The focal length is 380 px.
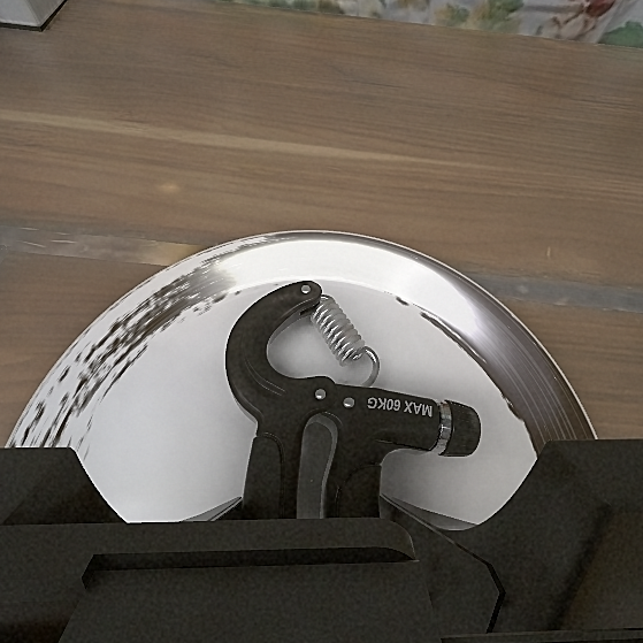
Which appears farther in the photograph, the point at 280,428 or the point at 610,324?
the point at 610,324

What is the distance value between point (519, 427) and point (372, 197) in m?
0.16

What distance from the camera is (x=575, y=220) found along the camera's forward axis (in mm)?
247

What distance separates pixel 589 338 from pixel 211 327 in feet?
0.69

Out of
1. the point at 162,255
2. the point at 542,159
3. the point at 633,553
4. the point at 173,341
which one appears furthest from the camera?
the point at 542,159

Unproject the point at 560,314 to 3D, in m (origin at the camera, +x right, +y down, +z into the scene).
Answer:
(0.139, -0.004, 0.216)

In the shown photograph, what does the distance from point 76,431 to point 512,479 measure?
20.1cm

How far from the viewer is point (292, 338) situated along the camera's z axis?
0.20 m

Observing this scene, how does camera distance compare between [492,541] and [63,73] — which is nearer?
[492,541]

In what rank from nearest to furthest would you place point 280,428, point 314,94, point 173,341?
point 280,428, point 173,341, point 314,94

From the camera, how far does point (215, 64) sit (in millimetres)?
304

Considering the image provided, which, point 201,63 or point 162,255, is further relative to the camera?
point 201,63

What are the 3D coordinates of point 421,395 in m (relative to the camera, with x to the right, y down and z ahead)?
(0.051, 0.037, 0.190)

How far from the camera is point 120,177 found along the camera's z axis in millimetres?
250

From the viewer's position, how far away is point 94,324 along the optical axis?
0.19 metres

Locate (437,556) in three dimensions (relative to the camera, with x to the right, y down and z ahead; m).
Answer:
(0.026, 0.053, 0.085)

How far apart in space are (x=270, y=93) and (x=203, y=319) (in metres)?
0.20

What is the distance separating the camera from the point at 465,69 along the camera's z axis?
313 millimetres

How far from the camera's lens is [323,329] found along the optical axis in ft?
0.55

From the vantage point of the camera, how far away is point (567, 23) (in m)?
0.33

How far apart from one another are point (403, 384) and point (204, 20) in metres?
0.36

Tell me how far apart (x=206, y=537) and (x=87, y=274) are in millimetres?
226

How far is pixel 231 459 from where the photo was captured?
0.573 ft
